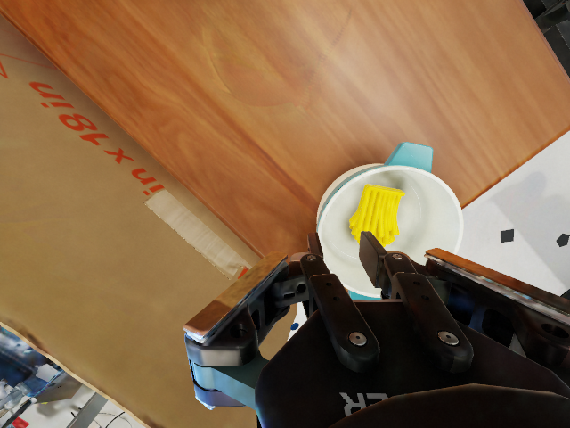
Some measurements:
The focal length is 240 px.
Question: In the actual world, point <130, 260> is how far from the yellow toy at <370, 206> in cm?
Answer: Approx. 23 centimetres.

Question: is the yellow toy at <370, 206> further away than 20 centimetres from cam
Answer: Yes.

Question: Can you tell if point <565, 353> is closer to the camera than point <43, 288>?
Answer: Yes.

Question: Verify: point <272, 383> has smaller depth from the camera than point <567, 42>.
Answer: Yes.

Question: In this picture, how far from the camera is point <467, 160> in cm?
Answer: Approx. 24 centimetres.

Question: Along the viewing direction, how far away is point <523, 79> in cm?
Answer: Approx. 22 centimetres.

